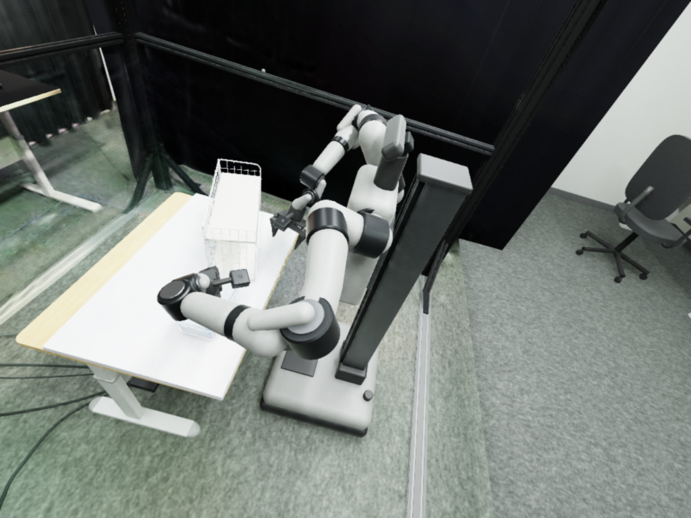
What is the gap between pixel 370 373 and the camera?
144.6 centimetres

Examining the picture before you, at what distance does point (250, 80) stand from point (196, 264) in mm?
1337

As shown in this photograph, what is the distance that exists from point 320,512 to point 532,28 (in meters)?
2.58

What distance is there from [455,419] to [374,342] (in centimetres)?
76.9

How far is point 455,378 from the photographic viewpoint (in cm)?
173.8

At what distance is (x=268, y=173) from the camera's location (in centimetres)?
222.0

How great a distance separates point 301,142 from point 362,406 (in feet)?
5.30

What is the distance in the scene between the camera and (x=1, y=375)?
129.1 centimetres

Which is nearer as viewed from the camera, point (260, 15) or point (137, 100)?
point (260, 15)

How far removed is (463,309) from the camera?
212.0 centimetres

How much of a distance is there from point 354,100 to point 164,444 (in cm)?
198.2

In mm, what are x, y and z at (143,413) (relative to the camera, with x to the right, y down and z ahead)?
(-823, 628, 1268)

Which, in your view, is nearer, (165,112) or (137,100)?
(137,100)

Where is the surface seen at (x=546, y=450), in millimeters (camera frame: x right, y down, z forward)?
(1015, 964, 1569)

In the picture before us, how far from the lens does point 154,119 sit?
1.94 meters

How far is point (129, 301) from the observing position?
3.210 ft

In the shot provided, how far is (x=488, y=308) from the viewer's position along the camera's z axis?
2176 millimetres

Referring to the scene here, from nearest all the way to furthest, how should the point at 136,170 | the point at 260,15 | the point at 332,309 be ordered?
the point at 332,309, the point at 260,15, the point at 136,170

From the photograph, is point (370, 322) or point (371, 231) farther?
point (370, 322)

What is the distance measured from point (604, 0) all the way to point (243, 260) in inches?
64.14

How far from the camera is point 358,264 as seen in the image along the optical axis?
2.872 ft

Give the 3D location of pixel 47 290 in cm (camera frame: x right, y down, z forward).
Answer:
(-151.5, 16.0, 158.4)

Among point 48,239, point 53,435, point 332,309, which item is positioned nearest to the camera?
point 332,309
